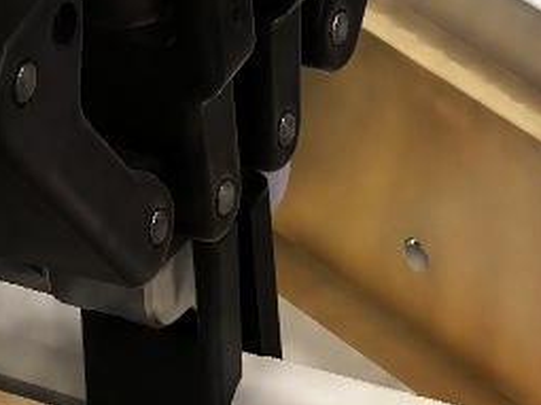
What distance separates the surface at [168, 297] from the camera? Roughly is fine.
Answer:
0.49m
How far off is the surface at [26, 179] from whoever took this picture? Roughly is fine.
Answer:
0.43m
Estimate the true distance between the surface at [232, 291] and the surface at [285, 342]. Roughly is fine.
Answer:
0.34m
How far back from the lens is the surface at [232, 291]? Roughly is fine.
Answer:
0.50m
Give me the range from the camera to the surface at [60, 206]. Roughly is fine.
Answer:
0.44m
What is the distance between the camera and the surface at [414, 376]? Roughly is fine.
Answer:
0.82m
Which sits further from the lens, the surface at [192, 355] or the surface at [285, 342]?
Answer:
the surface at [285, 342]
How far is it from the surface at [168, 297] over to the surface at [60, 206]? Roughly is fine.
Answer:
0.05m
